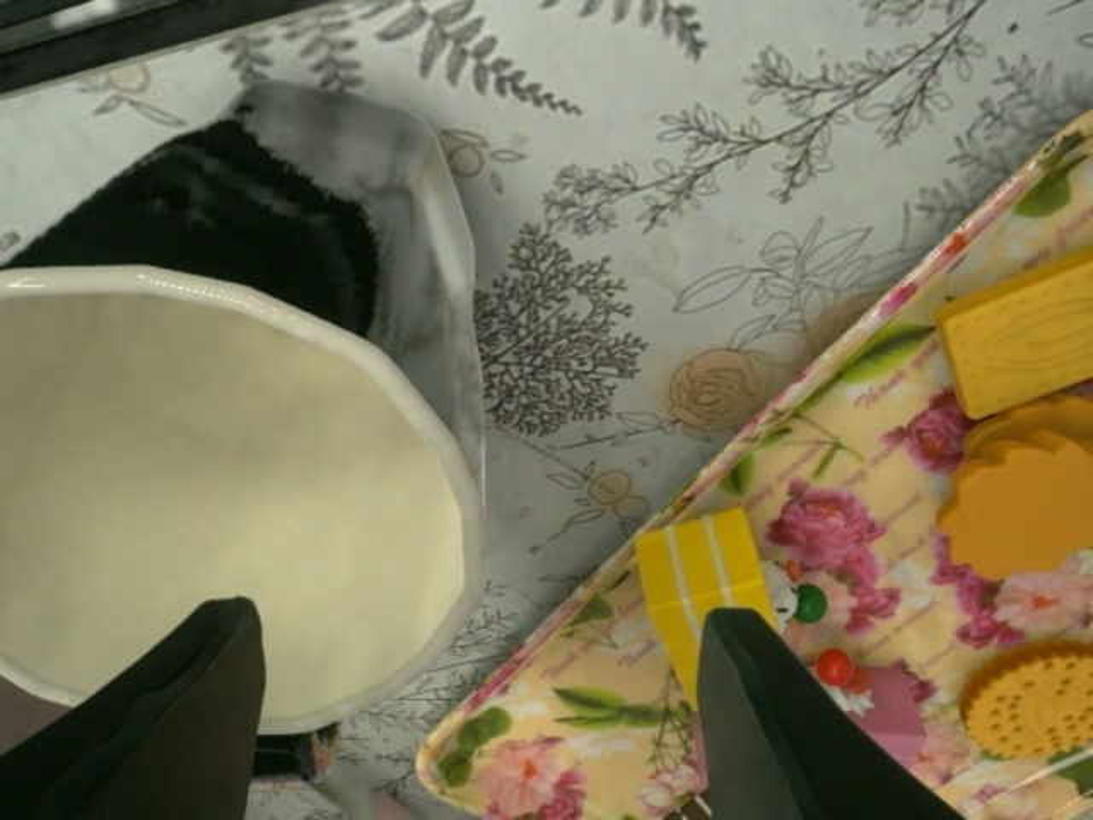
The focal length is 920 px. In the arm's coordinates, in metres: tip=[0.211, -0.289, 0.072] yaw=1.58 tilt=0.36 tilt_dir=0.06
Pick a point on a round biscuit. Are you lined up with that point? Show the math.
Round biscuit: pixel (1018, 697)
Spot straight below the gripper: (501, 252)
Error right in the picture ≈ 0.166 m
Error up in the picture ≈ -0.155 m
Picture right, in the arm's axes = (cos(yaw), sin(yaw)) = (cos(1.58), sin(1.58)) = (-0.009, 1.000)
Picture up, in the arm's axes = (-sin(yaw), cos(yaw)) = (-1.000, -0.009)
Move = error right · picture right + error up · picture up = 0.166 · (-0.009, 1.000) + (-0.155) · (-1.000, -0.009) = (0.154, 0.167) m
Goal = tip + move = (0.211, -0.289) + (0.154, 0.167) = (0.365, -0.122) m
Length of the move = √(0.154² + 0.167²) = 0.227 m
Lined up (within 0.02 m)? 0.227 ≥ 0.02, so no
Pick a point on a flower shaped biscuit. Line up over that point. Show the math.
Flower shaped biscuit: pixel (989, 509)
Spot straight below the gripper: (501, 252)
Error right in the picture ≈ 0.122 m
Error up in the picture ≈ -0.059 m
Picture right, in the arm's axes = (cos(yaw), sin(yaw)) = (cos(1.58), sin(1.58)) = (-0.009, 1.000)
Picture up, in the arm's axes = (-sin(yaw), cos(yaw)) = (-1.000, -0.009)
Move = error right · picture right + error up · picture up = 0.122 · (-0.009, 1.000) + (-0.059) · (-1.000, -0.009) = (0.058, 0.123) m
Goal = tip + move = (0.211, -0.289) + (0.058, 0.123) = (0.269, -0.166) m
Length of the move = √(0.058² + 0.123²) = 0.136 m
Lined up before the move (within 0.02 m)? 0.136 ≥ 0.02, so no
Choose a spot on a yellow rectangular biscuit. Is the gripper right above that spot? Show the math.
Yellow rectangular biscuit: pixel (981, 342)
Spot straight below the gripper: (501, 252)
Error right in the picture ≈ 0.118 m
Error up in the picture ≈ -0.020 m
Picture right, in the arm's axes = (cos(yaw), sin(yaw)) = (cos(1.58), sin(1.58)) = (-0.009, 1.000)
Picture up, in the arm's axes = (-sin(yaw), cos(yaw)) = (-1.000, -0.009)
Move = error right · picture right + error up · picture up = 0.118 · (-0.009, 1.000) + (-0.020) · (-1.000, -0.009) = (0.019, 0.118) m
Goal = tip + move = (0.211, -0.289) + (0.019, 0.118) = (0.230, -0.171) m
Length of the move = √(0.019² + 0.118²) = 0.120 m
Lined up (within 0.02 m)? 0.120 ≥ 0.02, so no
